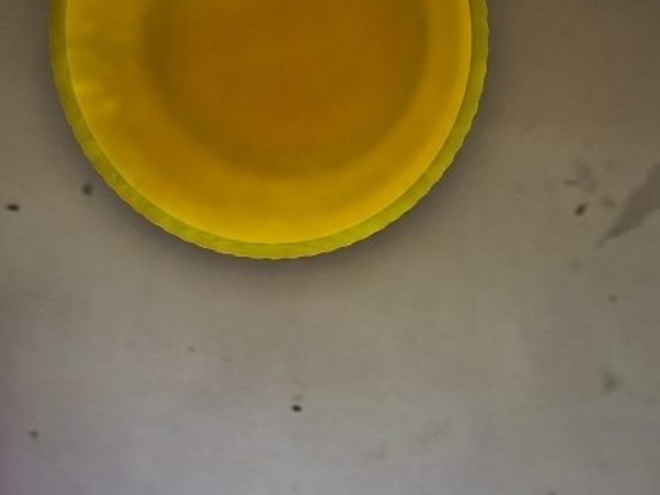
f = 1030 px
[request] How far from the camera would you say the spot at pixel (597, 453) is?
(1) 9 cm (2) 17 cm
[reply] 2
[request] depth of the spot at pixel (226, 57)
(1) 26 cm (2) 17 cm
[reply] 2
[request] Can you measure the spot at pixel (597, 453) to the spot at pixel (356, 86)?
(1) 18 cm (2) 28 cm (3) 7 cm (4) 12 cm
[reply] 3
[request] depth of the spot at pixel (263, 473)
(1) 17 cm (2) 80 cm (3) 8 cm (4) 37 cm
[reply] 1
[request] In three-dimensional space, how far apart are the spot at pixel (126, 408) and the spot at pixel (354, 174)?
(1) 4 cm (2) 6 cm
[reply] 2
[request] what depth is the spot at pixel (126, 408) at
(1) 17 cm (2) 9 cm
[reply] 1
